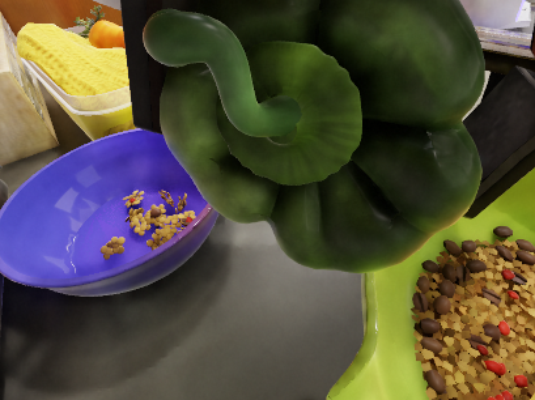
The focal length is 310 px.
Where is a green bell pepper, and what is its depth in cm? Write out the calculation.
Location: (319, 137)
Endpoints: (199, 191), (464, 9)
Apparent size = √((464 - 199)² + (191 - 9)²) = 321 px
True size ≈ 6.6 cm
Distance from the camera = focal length · true size / apparent size = 310 · 6.6 / 321 = 6.4 cm
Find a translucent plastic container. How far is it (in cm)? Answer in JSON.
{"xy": [93, 110], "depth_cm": 25.6}
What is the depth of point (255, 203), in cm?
7.2
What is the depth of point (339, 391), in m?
0.08
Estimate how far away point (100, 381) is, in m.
0.16
